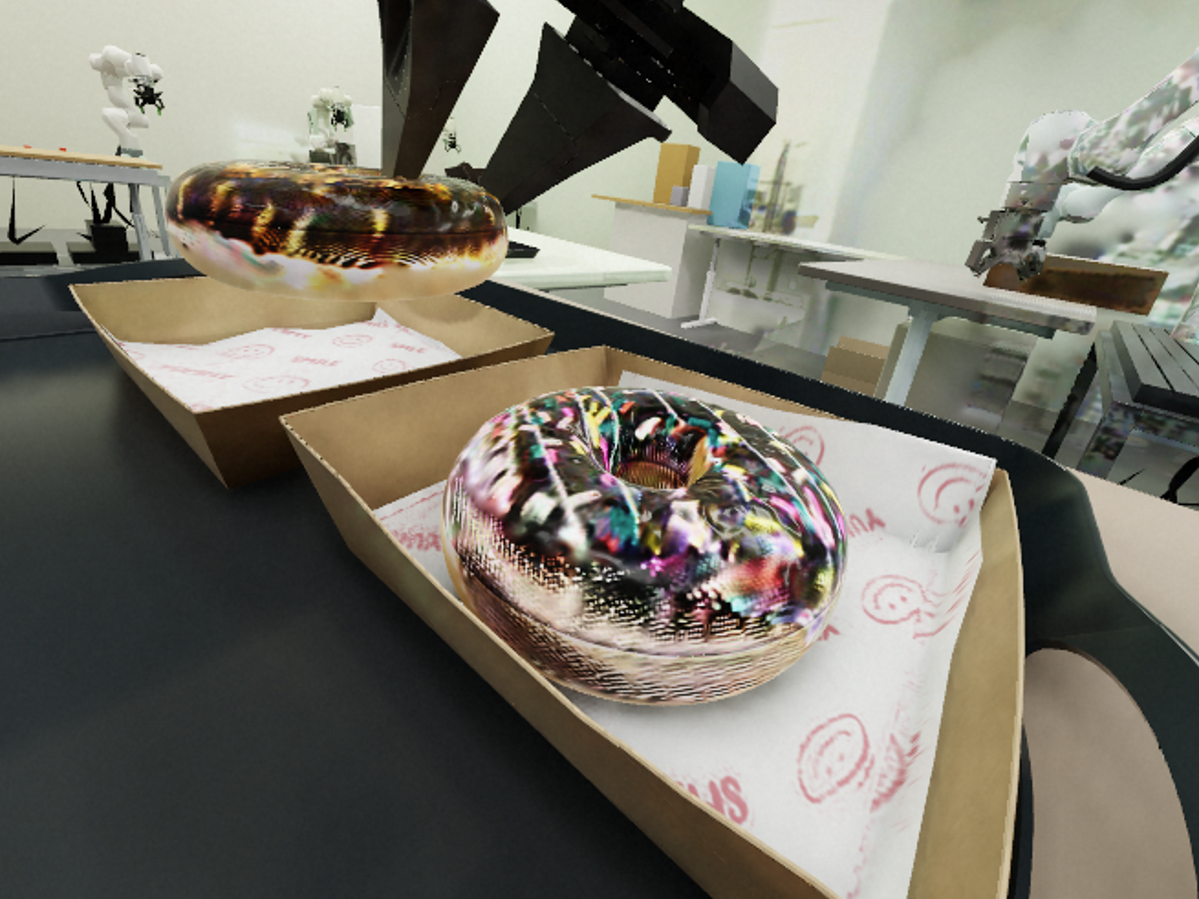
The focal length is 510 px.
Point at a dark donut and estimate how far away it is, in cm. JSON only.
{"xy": [718, 597], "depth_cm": 8.8}
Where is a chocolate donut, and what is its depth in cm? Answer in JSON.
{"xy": [346, 216], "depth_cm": 12.5}
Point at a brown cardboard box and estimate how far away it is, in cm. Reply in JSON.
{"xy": [416, 453], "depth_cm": 14.9}
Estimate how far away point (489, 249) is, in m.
0.154
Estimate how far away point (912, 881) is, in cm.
6.7
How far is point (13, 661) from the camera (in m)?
0.096
